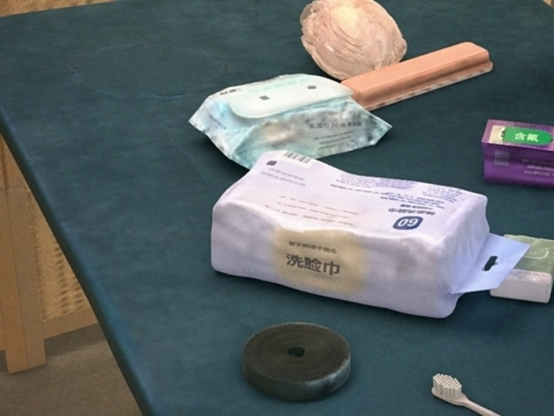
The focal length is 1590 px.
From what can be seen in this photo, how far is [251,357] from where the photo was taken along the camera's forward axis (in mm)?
1276

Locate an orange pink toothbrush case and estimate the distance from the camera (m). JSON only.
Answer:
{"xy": [377, 81], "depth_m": 1.729}

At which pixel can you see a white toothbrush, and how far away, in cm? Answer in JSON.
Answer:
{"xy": [440, 390], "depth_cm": 124.9}

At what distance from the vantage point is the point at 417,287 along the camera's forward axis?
132.9 centimetres

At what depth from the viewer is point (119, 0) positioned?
6.597 ft

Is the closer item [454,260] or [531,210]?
[454,260]

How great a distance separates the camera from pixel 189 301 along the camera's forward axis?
1.384 m

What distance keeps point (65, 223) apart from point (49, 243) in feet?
3.405

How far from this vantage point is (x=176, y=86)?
177.9cm

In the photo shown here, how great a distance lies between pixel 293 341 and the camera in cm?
129.5

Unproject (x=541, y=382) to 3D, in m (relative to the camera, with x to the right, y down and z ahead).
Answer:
(0.212, 0.140, 1.269)

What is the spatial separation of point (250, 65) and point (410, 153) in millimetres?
282

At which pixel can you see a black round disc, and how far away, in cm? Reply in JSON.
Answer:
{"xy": [291, 366], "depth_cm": 126.3}

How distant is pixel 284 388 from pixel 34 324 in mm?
1394

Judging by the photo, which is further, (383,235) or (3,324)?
(3,324)

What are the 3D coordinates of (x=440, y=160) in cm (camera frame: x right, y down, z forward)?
(16.6, -4.9, 161.2)

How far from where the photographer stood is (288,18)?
1.951m

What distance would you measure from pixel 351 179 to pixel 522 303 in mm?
187

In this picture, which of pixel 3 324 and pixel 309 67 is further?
pixel 3 324

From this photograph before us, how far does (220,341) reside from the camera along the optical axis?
1.329m
